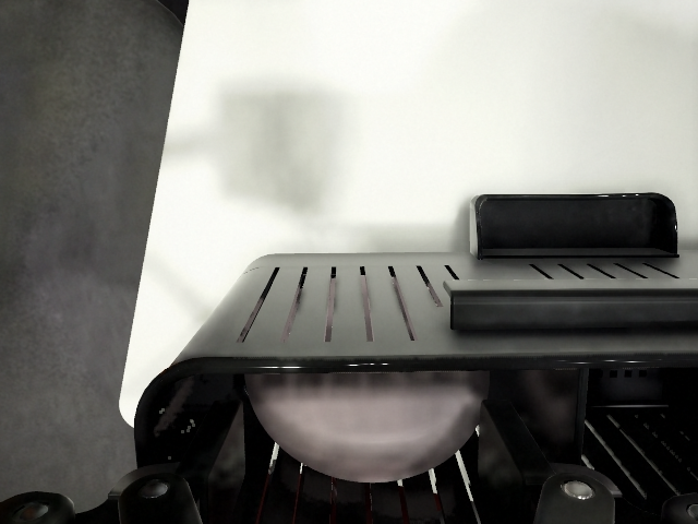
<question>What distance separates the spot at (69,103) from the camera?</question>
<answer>467 mm</answer>
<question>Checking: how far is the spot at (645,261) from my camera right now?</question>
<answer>205 mm</answer>
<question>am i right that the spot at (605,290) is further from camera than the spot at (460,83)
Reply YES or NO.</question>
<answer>NO</answer>
